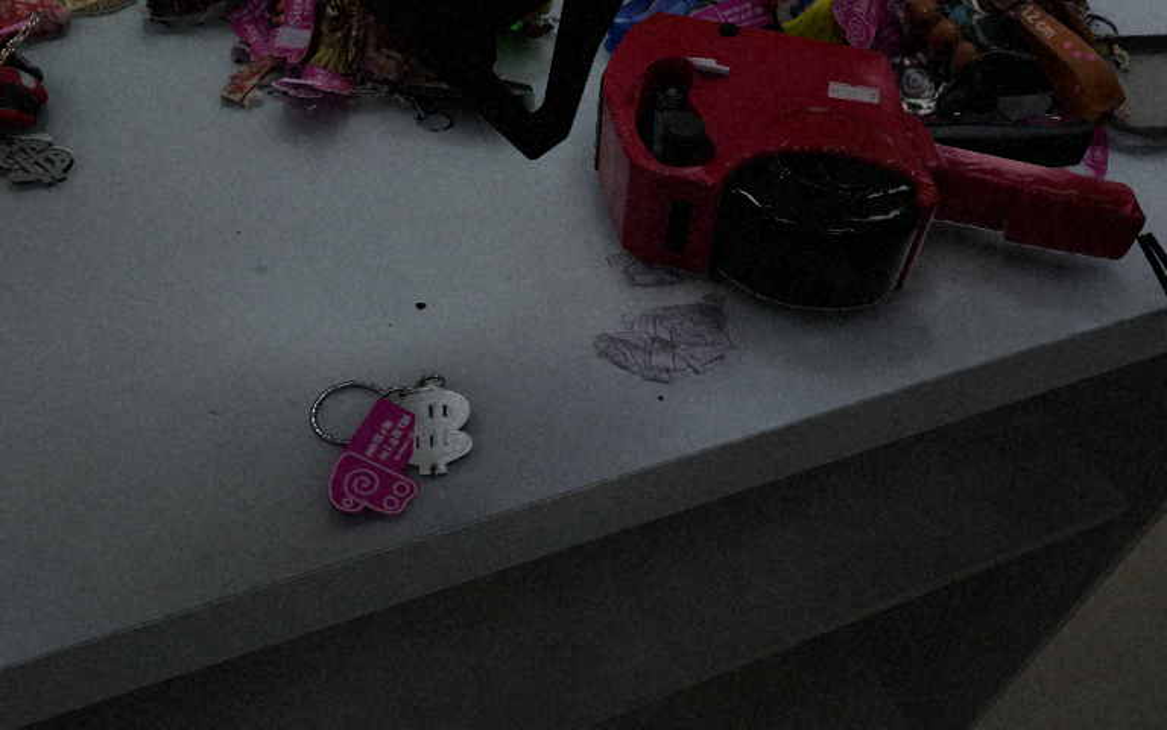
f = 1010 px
Operator: What's the minimum gripper opening that fits around the crumpled scraps seen at (693, 338)? Answer in a sentence.
Robot: The crumpled scraps seen at (693, 338) has a width of 5.3 centimetres.
Operator: What's the depth to the silver keychain seen at (353, 481)? Answer in a sentence.
Robot: The range from the camera to the silver keychain seen at (353, 481) is 34.4 centimetres.
Operator: How far does the crumpled scraps seen at (693, 338) lie from the point of view of this shot? Answer in a sentence.
Robot: The distance from the camera to the crumpled scraps seen at (693, 338) is 40.0 centimetres.
